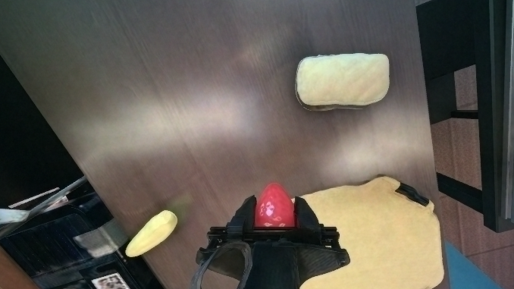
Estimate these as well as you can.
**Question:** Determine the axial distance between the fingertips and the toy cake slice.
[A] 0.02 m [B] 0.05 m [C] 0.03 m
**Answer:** A

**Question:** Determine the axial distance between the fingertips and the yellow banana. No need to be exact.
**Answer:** 0.03 m

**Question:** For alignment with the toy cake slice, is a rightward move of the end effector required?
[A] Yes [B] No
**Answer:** A

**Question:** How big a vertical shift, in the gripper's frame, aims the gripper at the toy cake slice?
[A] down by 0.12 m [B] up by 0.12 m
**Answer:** B

